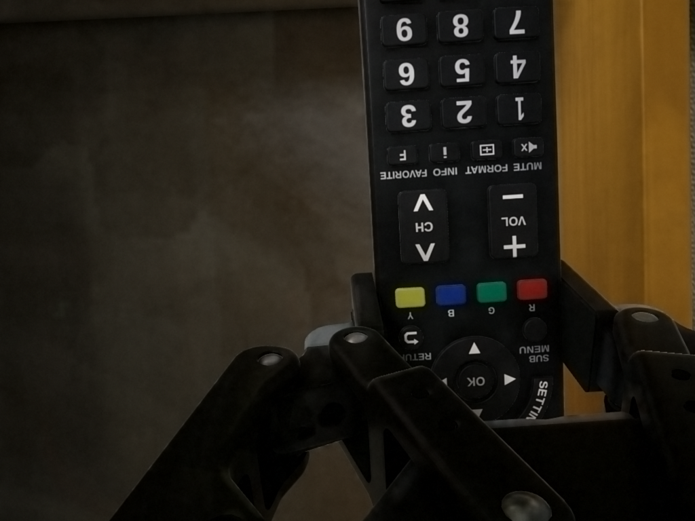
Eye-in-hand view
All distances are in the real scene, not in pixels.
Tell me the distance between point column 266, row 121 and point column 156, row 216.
Around 92 millimeters.

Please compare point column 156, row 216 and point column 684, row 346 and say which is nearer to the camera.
Point column 684, row 346.

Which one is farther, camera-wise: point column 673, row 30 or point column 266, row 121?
Point column 266, row 121.

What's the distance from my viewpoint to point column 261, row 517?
Around 77 millimeters.

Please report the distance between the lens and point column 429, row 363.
Around 150 millimeters.

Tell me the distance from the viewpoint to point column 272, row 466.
Around 118 millimeters.

